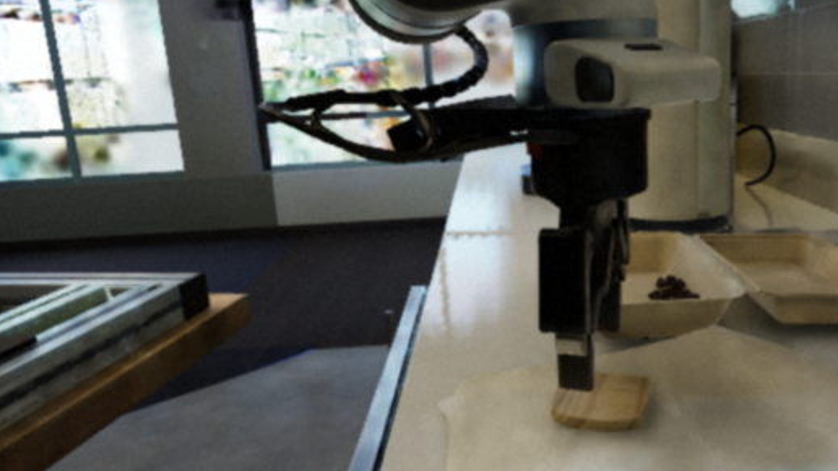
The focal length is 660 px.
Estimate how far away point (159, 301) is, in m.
0.60
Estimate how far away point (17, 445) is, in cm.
43.1
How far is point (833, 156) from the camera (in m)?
0.98
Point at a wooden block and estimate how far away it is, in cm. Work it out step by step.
Position in the image: (614, 401)
Opposite edges: (553, 397), (649, 406)
Span in the image = √((649 − 553)² + (406 − 397)²) = 96 px
True span ≈ 6.4 cm
Depth = focal length × true span / span in the image = 660 × 6.4 / 96 = 44.0 cm
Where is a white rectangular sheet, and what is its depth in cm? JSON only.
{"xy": [775, 421], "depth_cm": 42.8}
